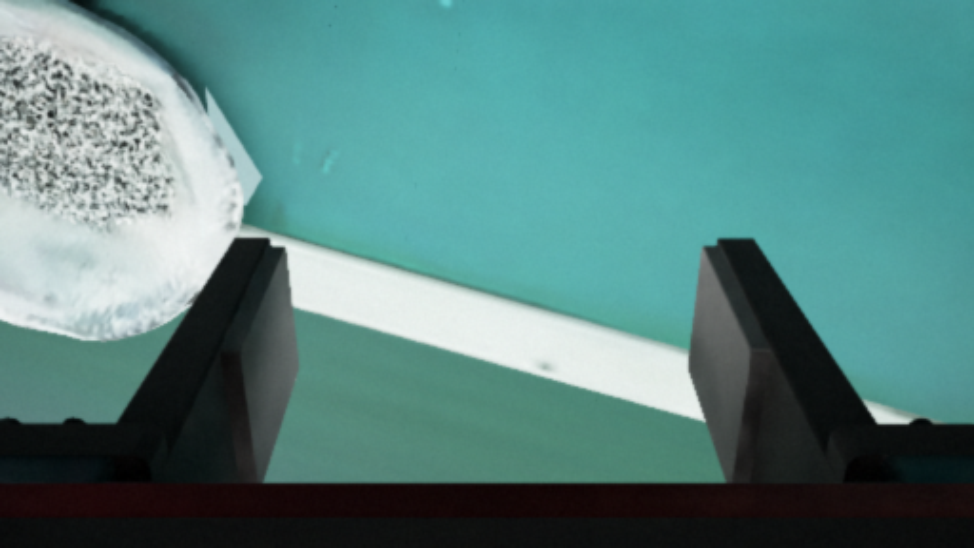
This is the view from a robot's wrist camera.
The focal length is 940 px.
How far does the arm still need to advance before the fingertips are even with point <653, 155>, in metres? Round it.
Approximately 0.15m
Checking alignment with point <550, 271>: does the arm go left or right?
Right
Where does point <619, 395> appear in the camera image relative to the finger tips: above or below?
Below
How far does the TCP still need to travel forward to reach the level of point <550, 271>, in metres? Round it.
Approximately 0.16m
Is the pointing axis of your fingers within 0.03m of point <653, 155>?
No
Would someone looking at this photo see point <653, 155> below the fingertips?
No
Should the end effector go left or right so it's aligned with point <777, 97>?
Right
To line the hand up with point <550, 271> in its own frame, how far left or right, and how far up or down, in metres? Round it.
0.02m to the right / 0.08m down
